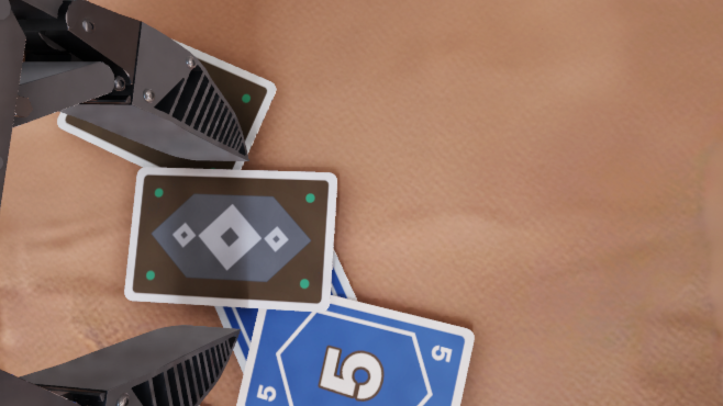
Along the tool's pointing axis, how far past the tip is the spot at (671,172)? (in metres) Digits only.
0.007

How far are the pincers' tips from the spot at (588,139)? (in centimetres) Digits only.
14.8

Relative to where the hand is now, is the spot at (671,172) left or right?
right

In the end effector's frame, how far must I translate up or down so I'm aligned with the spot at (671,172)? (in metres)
up: 0.026

